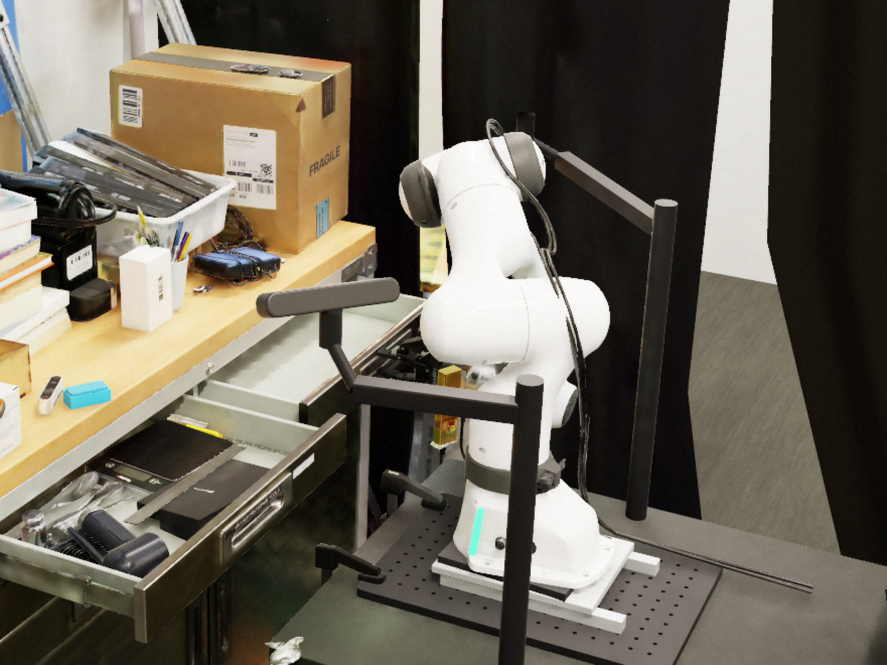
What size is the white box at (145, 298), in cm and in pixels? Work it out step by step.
Real size ≈ 14.6 cm
Edges: (144, 245), (147, 332)
Apparent size = √((147 − 144)² + (332 − 245)²) = 87 px
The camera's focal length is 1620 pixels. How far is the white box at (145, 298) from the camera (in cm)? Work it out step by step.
Distance from the camera = focal length × real size / apparent size = 1620 × 14.6 / 87 = 271.9 cm
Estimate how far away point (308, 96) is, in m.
2.95
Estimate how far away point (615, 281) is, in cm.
323.8
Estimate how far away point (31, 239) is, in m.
2.58
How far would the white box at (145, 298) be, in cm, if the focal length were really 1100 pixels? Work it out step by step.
Distance from the camera = focal length × real size / apparent size = 1100 × 14.6 / 87 = 184.6 cm
